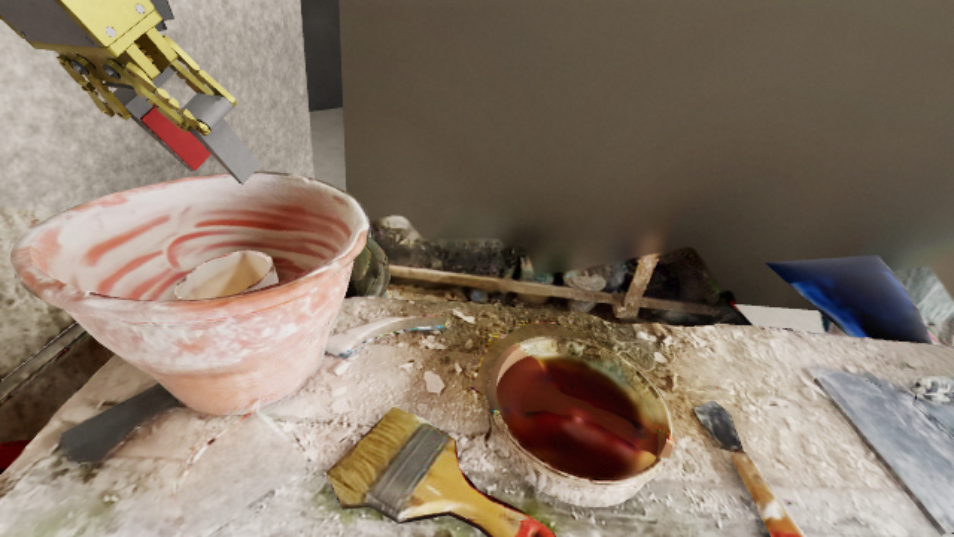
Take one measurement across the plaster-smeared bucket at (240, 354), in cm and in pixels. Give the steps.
Physical size ≈ 25.8 cm
Edges: (119, 192), (326, 342)
Size in the image = √((326 − 119)² + (342 − 192)²) = 256 px
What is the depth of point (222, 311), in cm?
30.5
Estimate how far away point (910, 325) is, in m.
0.962
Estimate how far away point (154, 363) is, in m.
0.344
